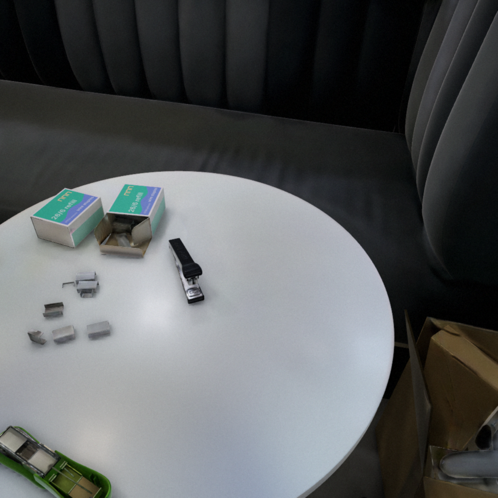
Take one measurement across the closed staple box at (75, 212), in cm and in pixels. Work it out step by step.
Real size: about 8.3 cm
Endpoints: (43, 239), (96, 196)
Size in pixels = sqrt((96 - 43)^2 + (239 - 196)^2) = 68 px
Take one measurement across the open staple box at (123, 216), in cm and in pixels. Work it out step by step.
Real size: about 6.2 cm
Endpoints: (107, 209), (155, 230)
Size in pixels = sqrt((155 - 107)^2 + (230 - 209)^2) = 52 px
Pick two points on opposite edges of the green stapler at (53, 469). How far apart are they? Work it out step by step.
Real size: about 2.9 cm
Endpoints: (42, 489), (62, 454)
Size in pixels = sqrt((62 - 42)^2 + (489 - 454)^2) = 40 px
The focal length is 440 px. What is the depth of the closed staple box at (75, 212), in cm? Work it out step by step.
Depth = focal length * real size / size in pixels = 440 * 8.3 / 68 = 53.7 cm
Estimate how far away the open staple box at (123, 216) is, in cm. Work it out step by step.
Depth = focal length * real size / size in pixels = 440 * 6.2 / 52 = 52.5 cm
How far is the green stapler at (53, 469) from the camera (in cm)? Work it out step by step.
Depth = focal length * real size / size in pixels = 440 * 2.9 / 40 = 31.9 cm
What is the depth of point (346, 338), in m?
0.440
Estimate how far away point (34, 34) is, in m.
1.015
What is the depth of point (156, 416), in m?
0.371
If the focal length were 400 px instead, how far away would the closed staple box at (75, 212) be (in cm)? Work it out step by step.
Depth = focal length * real size / size in pixels = 400 * 8.3 / 68 = 48.8 cm
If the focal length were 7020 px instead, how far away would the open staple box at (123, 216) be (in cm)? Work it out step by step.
Depth = focal length * real size / size in pixels = 7020 * 6.2 / 52 = 837.0 cm
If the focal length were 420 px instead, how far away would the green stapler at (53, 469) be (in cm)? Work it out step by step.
Depth = focal length * real size / size in pixels = 420 * 2.9 / 40 = 30.4 cm
